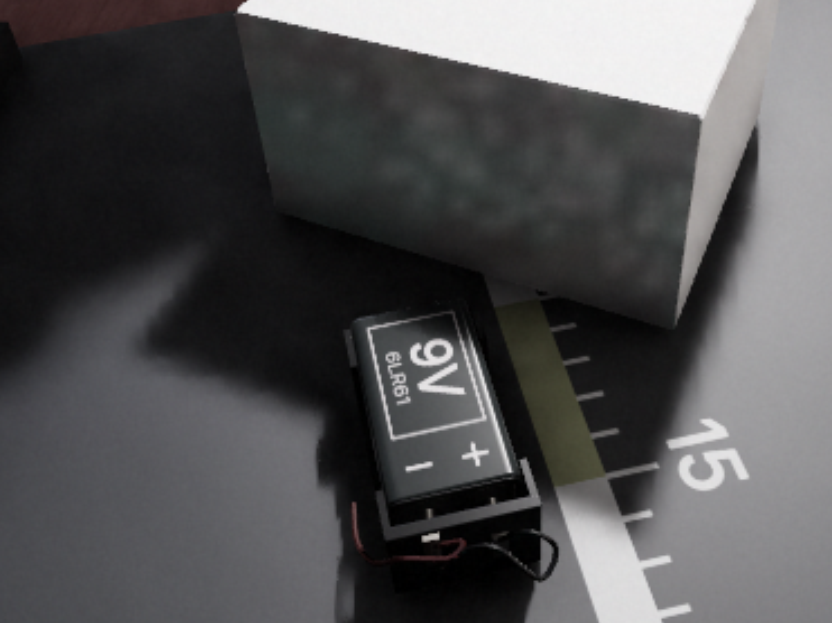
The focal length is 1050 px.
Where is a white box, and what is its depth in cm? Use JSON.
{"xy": [516, 75], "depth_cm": 21.3}
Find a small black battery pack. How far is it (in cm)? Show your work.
Location: (436, 467)
Edges: (408, 307), (462, 578)
Apparent span = √((462 − 408)² + (578 − 307)²) = 276 px
Actual span ≈ 5.6 cm
Depth = focal length × actual span / apparent span = 1050 × 5.6 / 276 = 21.3 cm
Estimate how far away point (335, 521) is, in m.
0.213
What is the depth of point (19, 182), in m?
0.296
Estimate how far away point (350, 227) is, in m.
0.269
